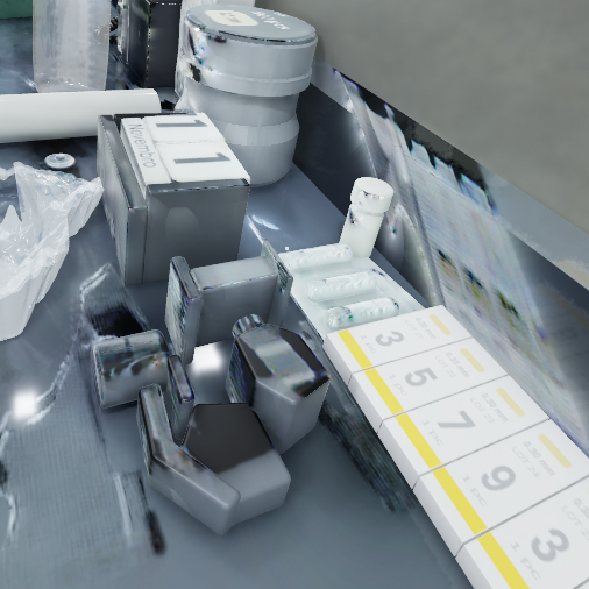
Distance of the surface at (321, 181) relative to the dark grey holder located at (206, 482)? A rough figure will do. 31 cm
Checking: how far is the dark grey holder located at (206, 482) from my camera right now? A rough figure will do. 24 cm
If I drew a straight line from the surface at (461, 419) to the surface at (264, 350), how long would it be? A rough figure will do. 11 cm
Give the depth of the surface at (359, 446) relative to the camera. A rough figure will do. 30 cm
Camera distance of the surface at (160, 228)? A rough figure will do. 32 cm
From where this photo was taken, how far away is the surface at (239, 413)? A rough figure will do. 27 cm
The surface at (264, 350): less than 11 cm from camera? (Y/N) N
